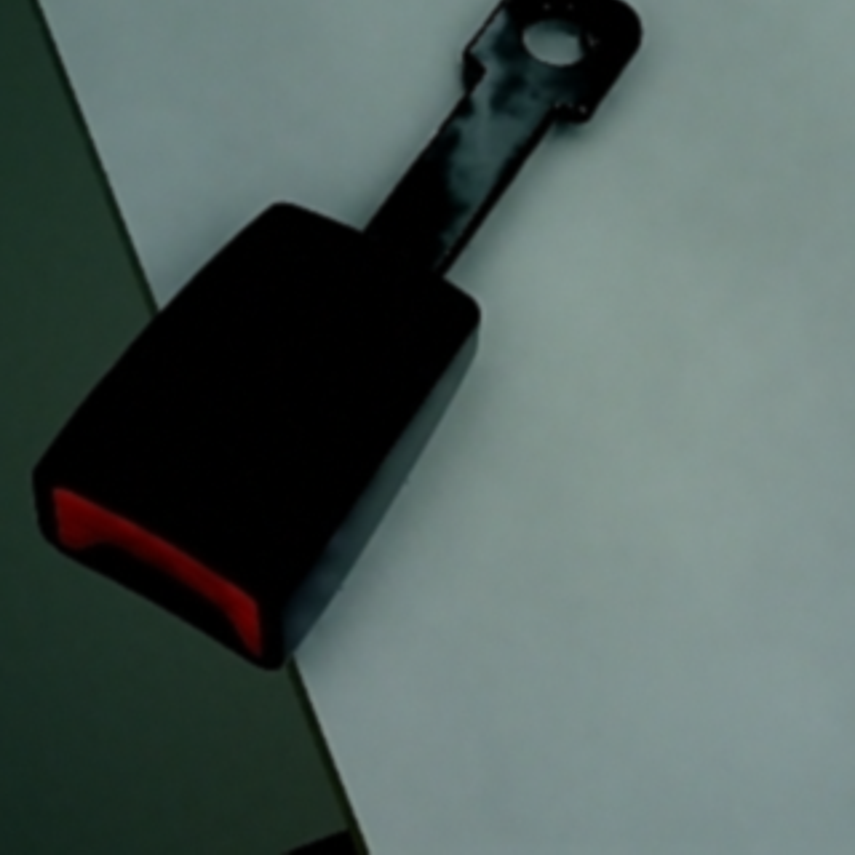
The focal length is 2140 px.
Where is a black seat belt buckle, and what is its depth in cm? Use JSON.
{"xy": [185, 466], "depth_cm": 35.3}
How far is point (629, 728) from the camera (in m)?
0.369
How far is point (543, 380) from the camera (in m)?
0.400
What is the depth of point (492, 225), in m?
0.415
